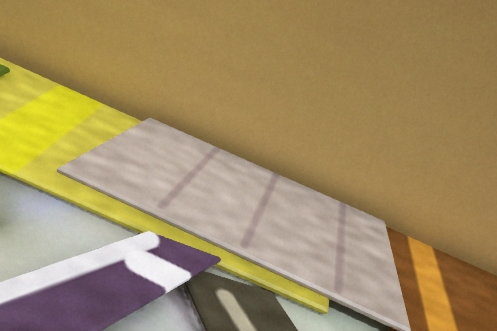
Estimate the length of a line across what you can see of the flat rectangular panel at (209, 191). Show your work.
True size ≈ 13.3 cm
Edge pixels: (104, 142), (398, 279)
Size in the image = √((398 − 104)² + (279 − 142)²) = 324 px
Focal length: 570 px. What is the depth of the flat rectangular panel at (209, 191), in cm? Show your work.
Depth = focal length × true size / size in the image = 570 × 13.3 / 324 = 23.4 cm
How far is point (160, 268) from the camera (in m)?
0.182
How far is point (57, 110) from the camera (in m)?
0.264
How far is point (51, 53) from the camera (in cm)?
29.3
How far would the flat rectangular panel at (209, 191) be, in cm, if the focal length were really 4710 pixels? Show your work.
Depth = focal length × true size / size in the image = 4710 × 13.3 / 324 = 193.3 cm
